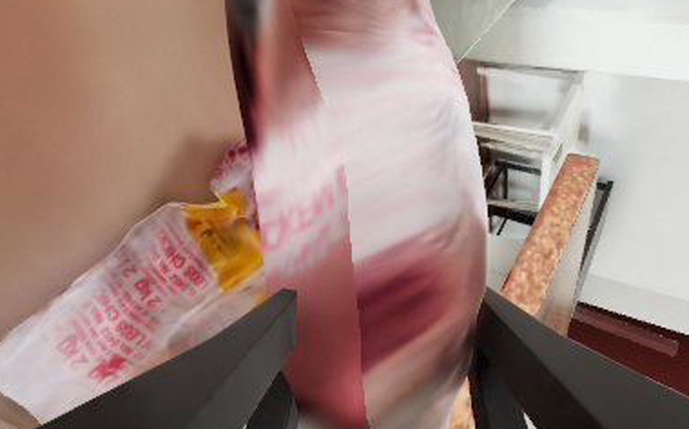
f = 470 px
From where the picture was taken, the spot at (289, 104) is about 93 millimeters away.
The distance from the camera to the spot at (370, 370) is 78 millimeters.
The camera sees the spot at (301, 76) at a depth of 92 millimeters.
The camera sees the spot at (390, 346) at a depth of 76 millimeters.
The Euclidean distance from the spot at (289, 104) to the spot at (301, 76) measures 6 millimeters.
